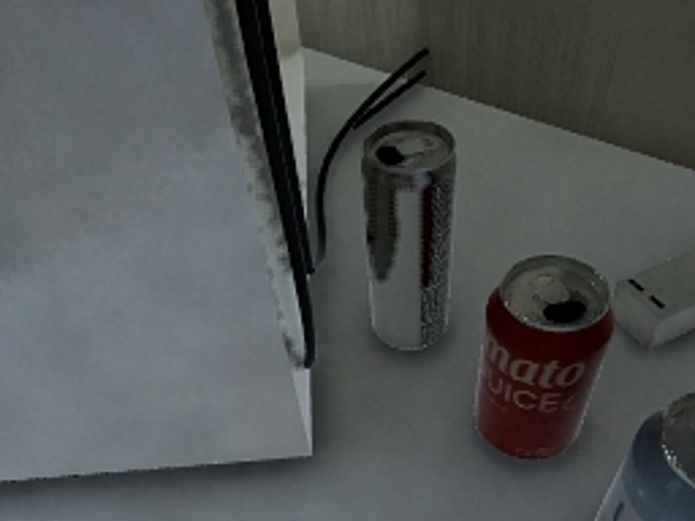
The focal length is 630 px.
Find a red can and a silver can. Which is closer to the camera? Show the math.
Red can: at (538, 326), depth ≈ 31.2 cm
Silver can: at (405, 229), depth ≈ 37.9 cm
Depths: 31.2 < 37.9
Closer: red can
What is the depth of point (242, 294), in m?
0.29
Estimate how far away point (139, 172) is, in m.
0.24
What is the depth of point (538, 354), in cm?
31.8
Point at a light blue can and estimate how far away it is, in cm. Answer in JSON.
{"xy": [685, 489], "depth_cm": 25.4}
